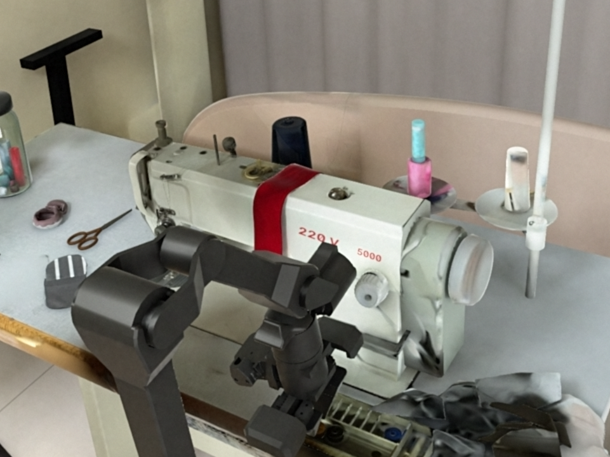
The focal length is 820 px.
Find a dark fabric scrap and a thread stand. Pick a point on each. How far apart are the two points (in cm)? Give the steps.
Dark fabric scrap: pixel (536, 451), depth: about 92.5 cm
Thread stand: pixel (484, 205), depth: about 125.9 cm
Offset across the image: about 25.8 cm
Depth offset = 125.9 - 92.5 = 33.4 cm
Distance = sqrt(offset across the image^2 + depth offset^2) = sqrt(25.8^2 + 33.4^2) = 42.2 cm
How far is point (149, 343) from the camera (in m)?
0.623
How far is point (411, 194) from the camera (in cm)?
129.1
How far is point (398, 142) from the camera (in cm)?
166.0
